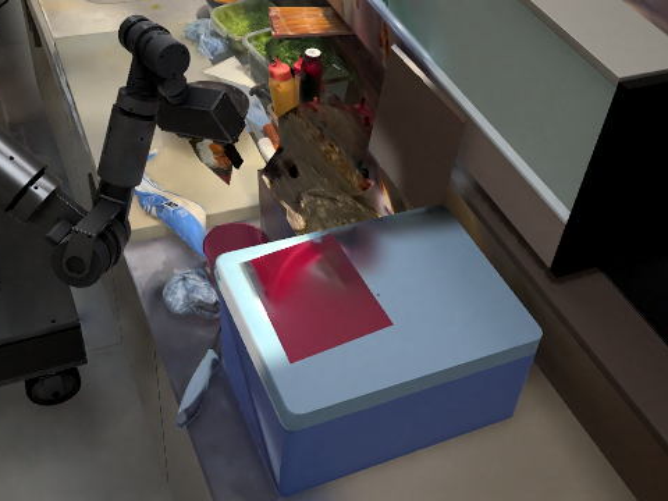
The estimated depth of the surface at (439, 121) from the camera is 4.6ft.
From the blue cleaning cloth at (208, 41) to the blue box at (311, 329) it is 3.6ft.
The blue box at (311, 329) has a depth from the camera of 4.0ft.
